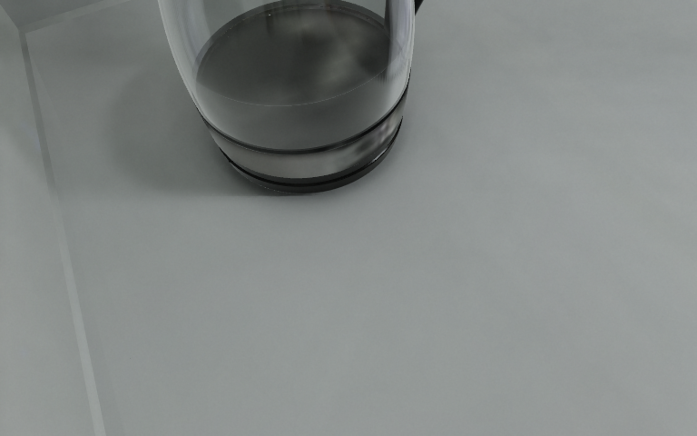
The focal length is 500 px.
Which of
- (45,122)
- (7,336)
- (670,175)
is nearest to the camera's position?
(7,336)

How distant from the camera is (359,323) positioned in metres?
0.316

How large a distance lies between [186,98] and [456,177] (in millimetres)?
235

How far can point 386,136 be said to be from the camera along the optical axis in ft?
1.146

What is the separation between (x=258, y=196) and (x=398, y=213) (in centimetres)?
10.4

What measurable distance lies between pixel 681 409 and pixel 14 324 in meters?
0.358

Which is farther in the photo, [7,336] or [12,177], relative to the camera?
[12,177]

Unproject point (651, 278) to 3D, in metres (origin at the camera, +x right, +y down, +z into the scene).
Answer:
(0.194, 0.039, 0.322)

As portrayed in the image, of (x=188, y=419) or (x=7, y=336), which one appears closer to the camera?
(x=7, y=336)

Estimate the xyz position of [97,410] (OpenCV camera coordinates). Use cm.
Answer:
(-14.7, 11.2, 29.5)

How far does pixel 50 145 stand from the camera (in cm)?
40.6

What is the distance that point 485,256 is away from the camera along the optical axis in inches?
13.21

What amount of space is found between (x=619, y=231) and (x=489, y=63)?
0.586ft

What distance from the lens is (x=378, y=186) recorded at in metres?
0.369

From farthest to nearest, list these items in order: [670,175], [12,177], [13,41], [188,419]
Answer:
[13,41], [670,175], [12,177], [188,419]

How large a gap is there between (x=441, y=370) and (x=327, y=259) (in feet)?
0.336

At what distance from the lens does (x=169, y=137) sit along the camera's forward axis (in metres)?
0.404

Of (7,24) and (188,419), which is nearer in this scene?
(188,419)

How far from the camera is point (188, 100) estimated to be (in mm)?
425

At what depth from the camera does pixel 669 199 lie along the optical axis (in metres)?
0.351

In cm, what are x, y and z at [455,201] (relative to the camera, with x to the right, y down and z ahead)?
(7.6, -1.2, 35.9)

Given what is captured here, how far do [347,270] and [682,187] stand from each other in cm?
24.4

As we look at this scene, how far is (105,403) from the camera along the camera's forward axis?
29.8cm
